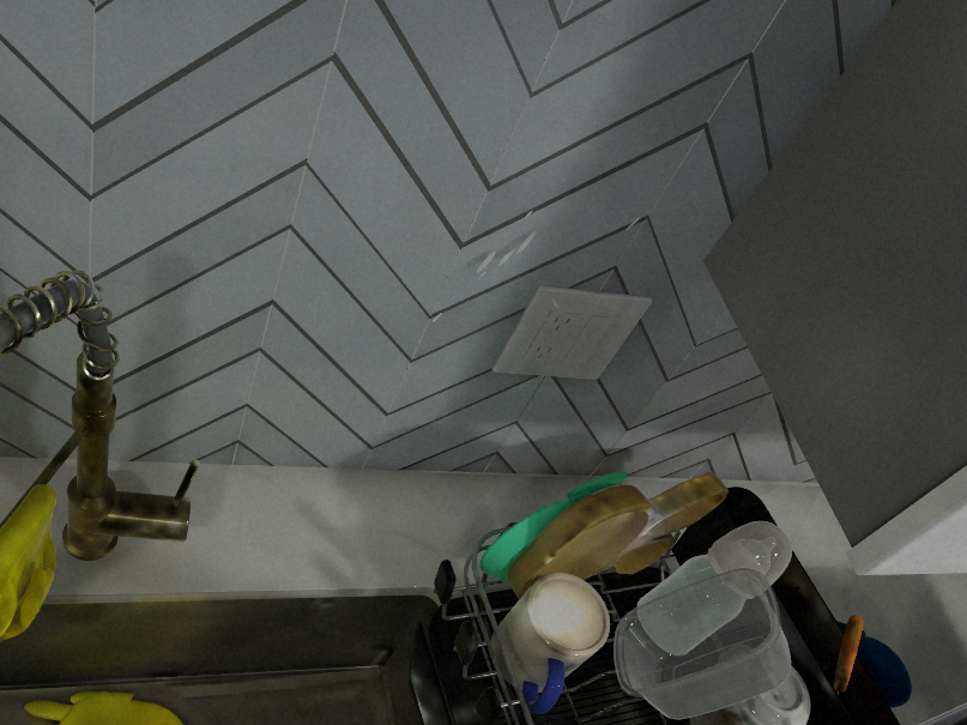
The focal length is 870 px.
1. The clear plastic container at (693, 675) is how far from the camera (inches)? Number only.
29.6
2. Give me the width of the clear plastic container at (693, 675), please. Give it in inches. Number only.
6.0
